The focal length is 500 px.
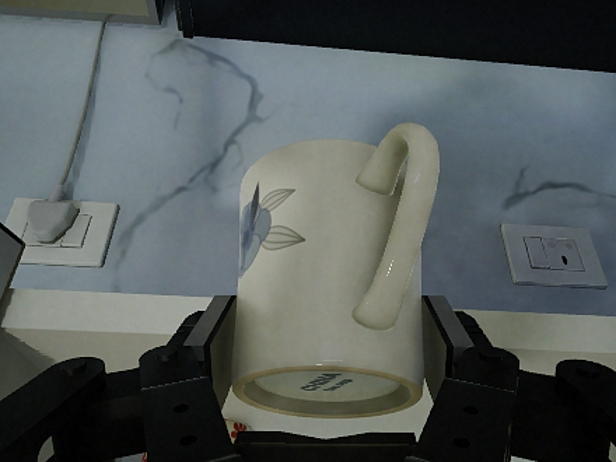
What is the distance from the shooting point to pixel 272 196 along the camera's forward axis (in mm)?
146

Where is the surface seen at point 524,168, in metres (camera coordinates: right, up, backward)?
(0.312, 0.090, -0.720)

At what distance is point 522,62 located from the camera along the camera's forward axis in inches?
33.54

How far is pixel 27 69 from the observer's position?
2.466 ft

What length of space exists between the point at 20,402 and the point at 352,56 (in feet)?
2.661

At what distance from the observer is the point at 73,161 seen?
26.10 inches

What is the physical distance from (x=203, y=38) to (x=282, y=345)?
2.618 feet

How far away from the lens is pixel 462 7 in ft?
2.533

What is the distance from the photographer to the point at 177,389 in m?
0.090

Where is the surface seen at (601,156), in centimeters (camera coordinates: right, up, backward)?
(44.1, 11.3, -74.8)

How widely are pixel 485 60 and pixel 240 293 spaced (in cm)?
83.5

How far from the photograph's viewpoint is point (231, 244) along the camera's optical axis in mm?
612

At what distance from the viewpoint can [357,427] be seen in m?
0.419

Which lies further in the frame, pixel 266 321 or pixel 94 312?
pixel 94 312

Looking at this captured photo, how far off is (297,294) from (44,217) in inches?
21.18

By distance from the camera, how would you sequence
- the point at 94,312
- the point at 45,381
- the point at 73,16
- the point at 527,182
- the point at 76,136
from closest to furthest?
the point at 45,381 < the point at 94,312 < the point at 76,136 < the point at 527,182 < the point at 73,16

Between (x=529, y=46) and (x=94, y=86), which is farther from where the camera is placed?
(x=529, y=46)
